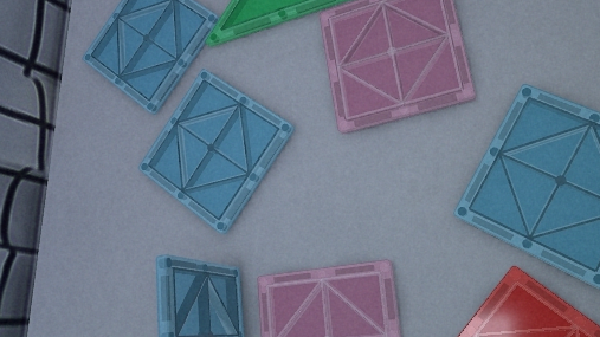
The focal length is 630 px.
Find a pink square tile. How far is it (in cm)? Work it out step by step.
Location: (406, 65)
Edges: (328, 69), (461, 34)
Size in the image = √((461 − 328)² + (69 − 34)²) = 138 px
Actual size ≈ 7.4 cm
Distance = focal length × actual size / size in the image = 630 × 7.4 / 138 = 33.8 cm
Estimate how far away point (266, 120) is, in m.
0.365
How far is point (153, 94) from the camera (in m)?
0.399
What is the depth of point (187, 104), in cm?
38.8
